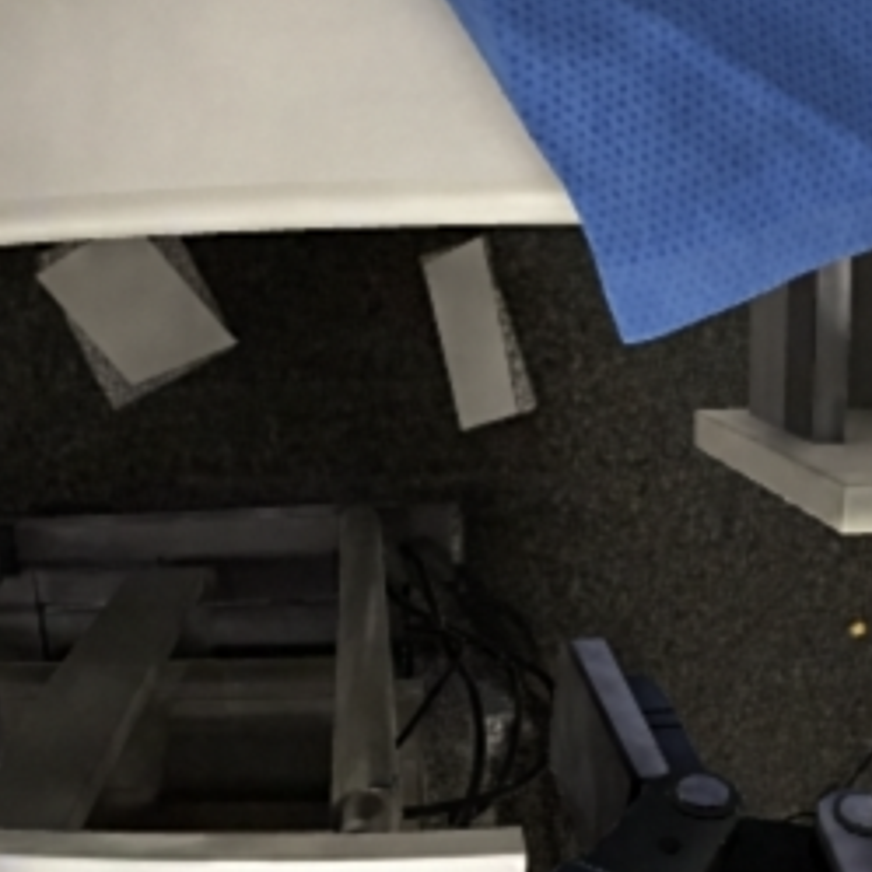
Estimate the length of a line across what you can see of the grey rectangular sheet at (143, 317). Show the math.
Actual size ≈ 17.4 cm
Endpoints: (82, 245), (182, 363)
Size in pixels = √((182 − 82)² + (363 − 245)²) = 155 px
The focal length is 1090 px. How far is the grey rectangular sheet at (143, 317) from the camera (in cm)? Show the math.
Depth = focal length × actual size / size in pixels = 1090 × 17.4 / 155 = 122.4 cm
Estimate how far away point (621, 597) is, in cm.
121.6
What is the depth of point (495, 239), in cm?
115.1
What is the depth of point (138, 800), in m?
0.938
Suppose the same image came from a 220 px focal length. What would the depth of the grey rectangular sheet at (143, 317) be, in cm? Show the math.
Depth = focal length × actual size / size in pixels = 220 × 17.4 / 155 = 24.7 cm
